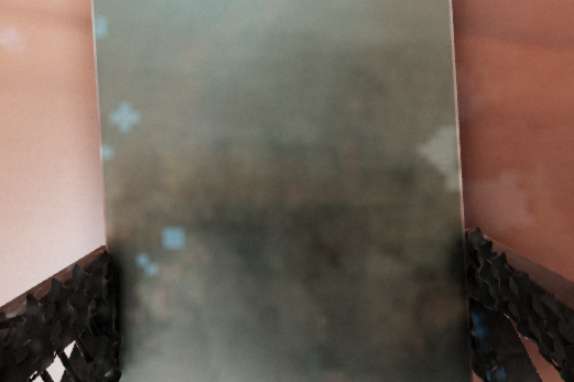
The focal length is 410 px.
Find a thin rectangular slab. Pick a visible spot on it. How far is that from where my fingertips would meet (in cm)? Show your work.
Where the fingertips would meet: at (282, 268), depth: about 9.6 cm
Thin rectangular slab: at (303, 363), depth: about 8.7 cm
Forward = object depth - fingertip depth = 8.7 - 9.6 = -0.9 cm
Right of the fingertips: about 0.4 cm
Down from the fingertips: about 1.9 cm
Distance = sqrt(forward^2 + right^2 + down^2) = sqrt((-0.9)^2 + 0.4^2 + 1.9^2) = 2.1 cm
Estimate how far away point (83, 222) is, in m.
0.112
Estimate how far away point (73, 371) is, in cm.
7.6
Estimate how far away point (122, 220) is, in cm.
9.0
